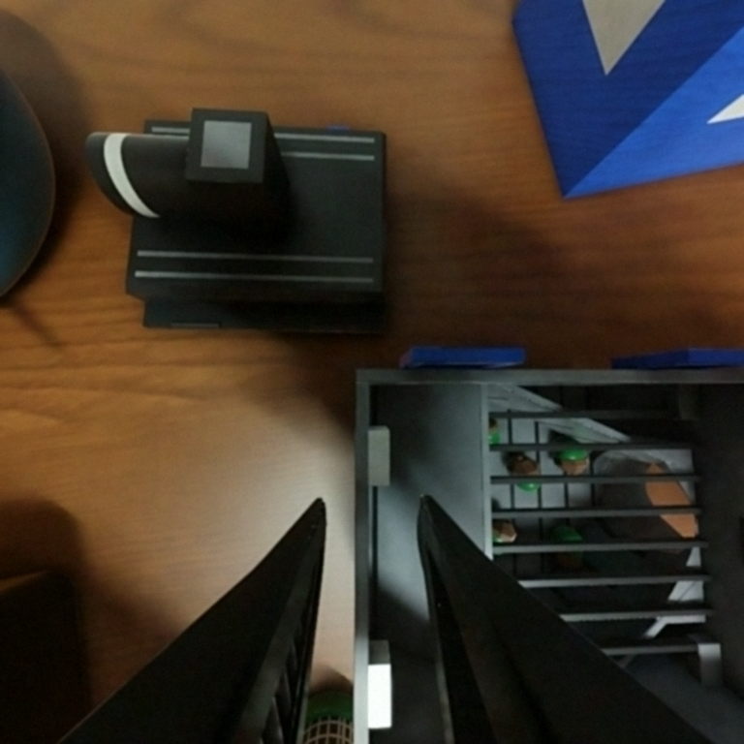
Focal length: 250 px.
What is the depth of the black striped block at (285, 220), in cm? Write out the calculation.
Physical size ≈ 13.2 cm
Edge pixels: (132, 217), (386, 222)
Apparent size = √((386 − 132)² + (222 − 217)²) = 254 px
Distance from the camera = focal length × physical size / apparent size = 250 × 13.2 / 254 = 13.0 cm
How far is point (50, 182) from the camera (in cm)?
13.7
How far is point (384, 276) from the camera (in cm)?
13.4
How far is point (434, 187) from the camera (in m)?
0.16
